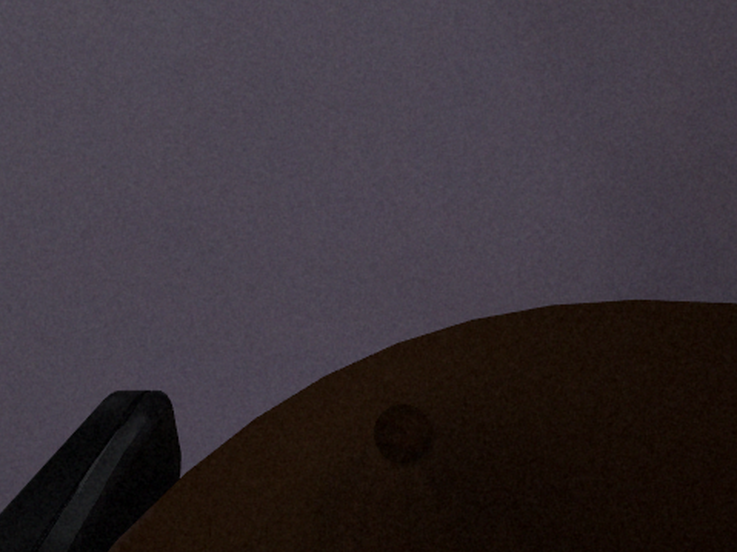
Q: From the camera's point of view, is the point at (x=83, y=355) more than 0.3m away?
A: Yes.
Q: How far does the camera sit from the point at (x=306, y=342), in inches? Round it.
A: About 21in.
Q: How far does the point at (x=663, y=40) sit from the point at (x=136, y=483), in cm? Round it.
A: About 39cm.
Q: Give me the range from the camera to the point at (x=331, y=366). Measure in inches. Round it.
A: About 21in.
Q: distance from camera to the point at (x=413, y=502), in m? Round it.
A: About 0.21m.
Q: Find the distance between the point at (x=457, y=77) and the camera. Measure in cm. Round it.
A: About 42cm.
